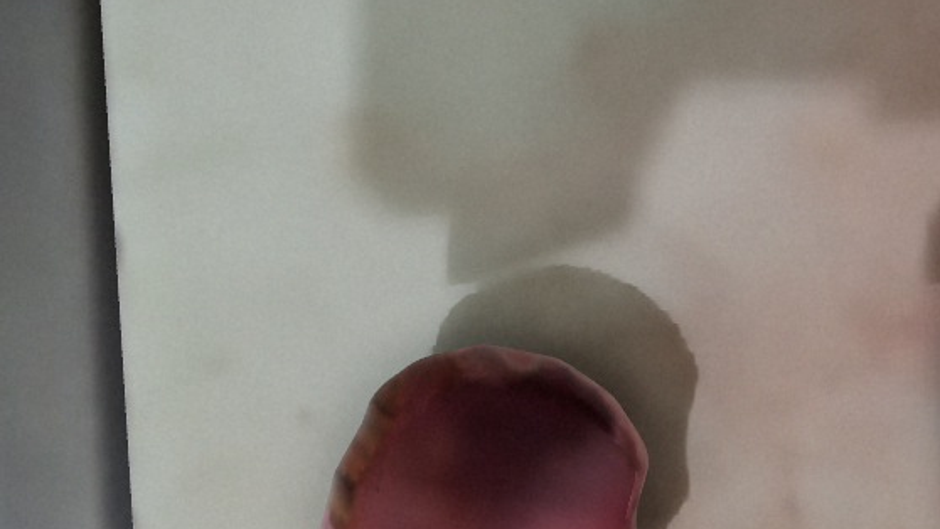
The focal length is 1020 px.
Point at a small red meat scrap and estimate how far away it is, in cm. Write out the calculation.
Location: (470, 521)
Edges: (338, 464), (636, 528)
Size in pixels = sqrt((636 - 338)^2 + (528 - 464)^2) = 305 px
Actual size: about 4.7 cm
Depth = focal length * actual size / size in pixels = 1020 * 4.7 / 305 = 15.7 cm
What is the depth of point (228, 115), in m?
0.176
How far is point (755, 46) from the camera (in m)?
0.177
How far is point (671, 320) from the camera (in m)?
0.180
